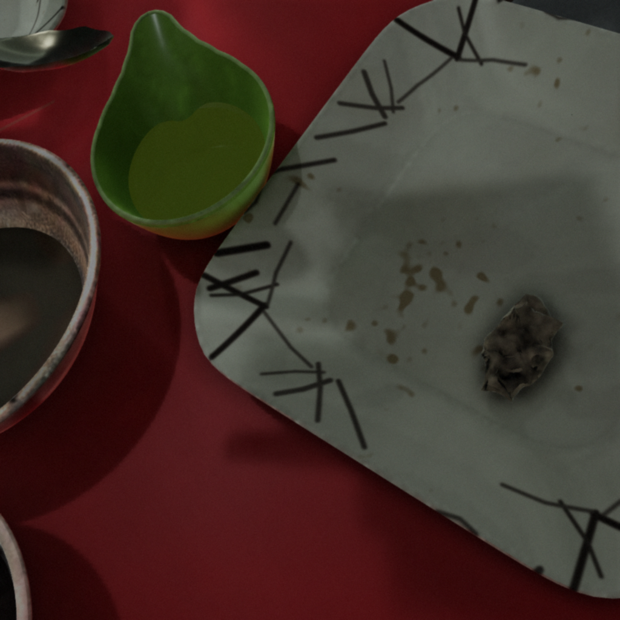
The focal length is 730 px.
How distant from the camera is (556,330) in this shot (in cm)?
27.4

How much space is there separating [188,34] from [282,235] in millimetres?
109

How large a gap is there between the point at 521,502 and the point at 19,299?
0.23 meters

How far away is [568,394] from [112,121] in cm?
23.0

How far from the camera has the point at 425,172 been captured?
1.056 ft

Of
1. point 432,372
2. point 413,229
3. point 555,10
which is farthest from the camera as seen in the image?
point 555,10

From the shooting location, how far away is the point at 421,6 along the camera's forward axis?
33.4 centimetres

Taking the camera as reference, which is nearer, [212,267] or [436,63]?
[212,267]

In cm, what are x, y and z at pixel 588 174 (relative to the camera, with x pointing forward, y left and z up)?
(30.3, -11.6, 5.7)

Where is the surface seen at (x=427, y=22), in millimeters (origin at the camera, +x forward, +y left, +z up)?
(334, -54, 132)

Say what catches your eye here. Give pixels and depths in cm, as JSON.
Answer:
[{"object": "metal spoon", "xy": [71, 40], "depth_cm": 25.8}, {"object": "green container", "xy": [176, 99], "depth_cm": 34.7}, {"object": "food scraps", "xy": [520, 367], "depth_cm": 26.9}]

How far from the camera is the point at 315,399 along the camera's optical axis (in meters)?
0.27

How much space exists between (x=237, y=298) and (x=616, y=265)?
15.1cm

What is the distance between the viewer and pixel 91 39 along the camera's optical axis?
0.25 m

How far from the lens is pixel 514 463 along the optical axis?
25.7 centimetres

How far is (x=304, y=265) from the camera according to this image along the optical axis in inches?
12.22

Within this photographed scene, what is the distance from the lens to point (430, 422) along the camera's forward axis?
0.27m

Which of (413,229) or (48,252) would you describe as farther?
(48,252)
